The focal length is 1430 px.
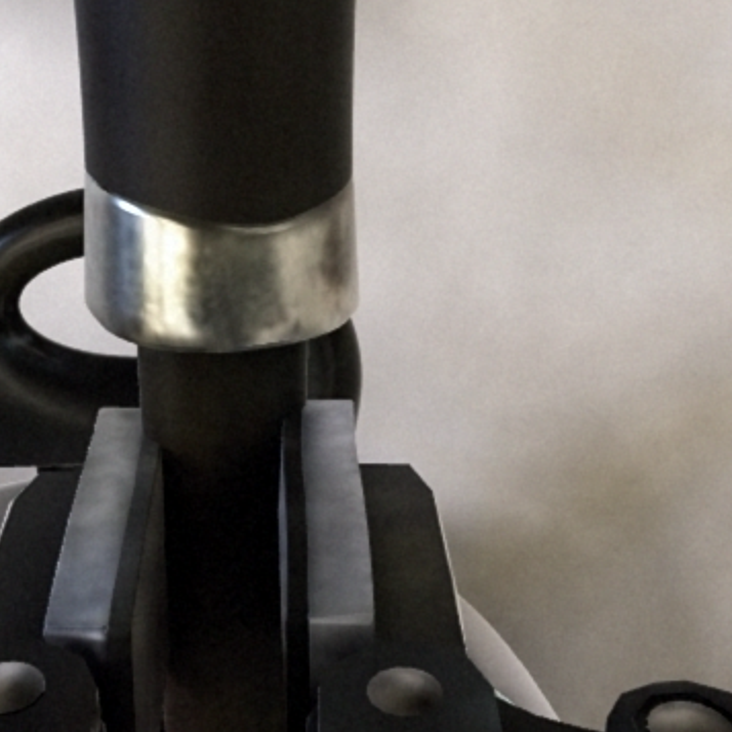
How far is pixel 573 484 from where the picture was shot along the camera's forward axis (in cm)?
38.4

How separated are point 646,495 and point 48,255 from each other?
0.20 meters

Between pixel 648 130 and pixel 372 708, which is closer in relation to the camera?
pixel 372 708

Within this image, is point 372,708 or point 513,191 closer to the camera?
point 372,708

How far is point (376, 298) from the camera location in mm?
365

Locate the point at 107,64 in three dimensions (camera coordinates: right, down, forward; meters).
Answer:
(-0.020, -0.024, 0.112)

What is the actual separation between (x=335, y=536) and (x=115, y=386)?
0.14 m

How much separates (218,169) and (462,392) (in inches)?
10.40

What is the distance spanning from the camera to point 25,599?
113mm

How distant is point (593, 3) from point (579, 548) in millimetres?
142

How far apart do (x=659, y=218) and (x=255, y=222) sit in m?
0.27

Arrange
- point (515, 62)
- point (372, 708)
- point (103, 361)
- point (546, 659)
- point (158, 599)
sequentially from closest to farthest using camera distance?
point (372, 708) < point (158, 599) < point (103, 361) < point (515, 62) < point (546, 659)

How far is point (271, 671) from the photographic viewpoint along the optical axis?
0.14 m

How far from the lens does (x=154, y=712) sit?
0.397 ft

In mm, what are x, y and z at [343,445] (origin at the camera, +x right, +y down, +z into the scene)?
(-2, 7, 126)

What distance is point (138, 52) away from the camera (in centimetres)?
11.0

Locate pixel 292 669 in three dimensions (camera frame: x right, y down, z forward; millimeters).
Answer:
(-6, 23, 106)

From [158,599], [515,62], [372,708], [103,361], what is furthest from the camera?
[515,62]

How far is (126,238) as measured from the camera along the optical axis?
0.12 m

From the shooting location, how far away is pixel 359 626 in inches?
4.12

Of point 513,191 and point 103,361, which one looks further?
point 513,191

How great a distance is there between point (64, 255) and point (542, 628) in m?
0.20

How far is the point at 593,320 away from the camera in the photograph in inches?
14.77
